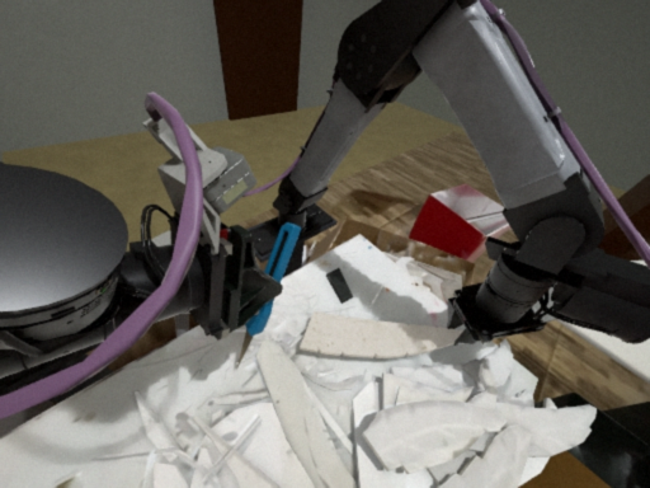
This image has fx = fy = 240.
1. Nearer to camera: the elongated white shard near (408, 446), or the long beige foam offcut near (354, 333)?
the elongated white shard
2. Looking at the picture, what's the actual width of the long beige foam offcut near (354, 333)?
61 mm
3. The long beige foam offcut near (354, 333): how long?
226 mm
